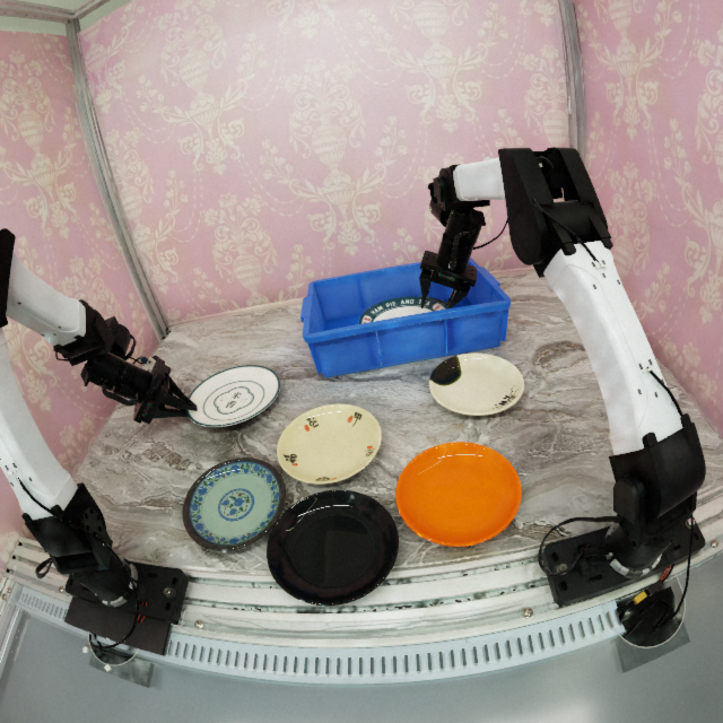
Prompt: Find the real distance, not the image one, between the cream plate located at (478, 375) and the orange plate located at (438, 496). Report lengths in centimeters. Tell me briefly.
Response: Estimated: 24.1 centimeters.

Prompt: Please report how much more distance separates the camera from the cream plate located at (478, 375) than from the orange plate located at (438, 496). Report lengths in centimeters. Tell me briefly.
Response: Estimated 17.0 centimeters.

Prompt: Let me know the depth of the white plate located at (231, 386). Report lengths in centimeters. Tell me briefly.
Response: 68.3 centimeters.

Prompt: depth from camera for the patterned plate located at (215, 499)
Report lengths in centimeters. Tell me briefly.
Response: About 47.2 centimeters.

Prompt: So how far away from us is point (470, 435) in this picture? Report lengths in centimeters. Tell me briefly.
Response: I'd say 50.6 centimeters.

